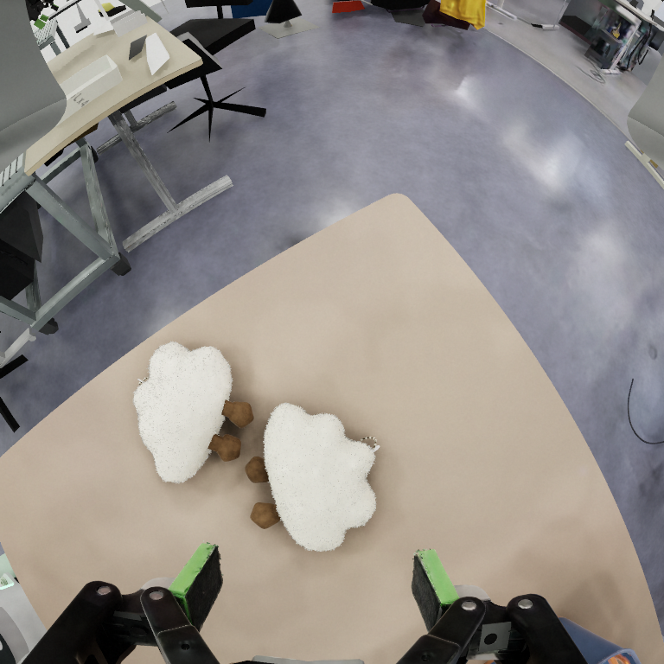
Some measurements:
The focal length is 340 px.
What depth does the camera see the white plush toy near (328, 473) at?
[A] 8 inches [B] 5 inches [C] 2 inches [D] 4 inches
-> A
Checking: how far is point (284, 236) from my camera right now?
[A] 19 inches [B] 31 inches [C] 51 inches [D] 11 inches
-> C
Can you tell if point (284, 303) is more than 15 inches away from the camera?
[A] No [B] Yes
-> A
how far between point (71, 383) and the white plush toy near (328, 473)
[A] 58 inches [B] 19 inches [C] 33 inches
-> A
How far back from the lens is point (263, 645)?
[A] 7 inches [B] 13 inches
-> A
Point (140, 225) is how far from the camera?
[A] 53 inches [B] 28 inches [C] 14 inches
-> A
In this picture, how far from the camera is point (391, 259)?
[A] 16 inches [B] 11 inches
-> B
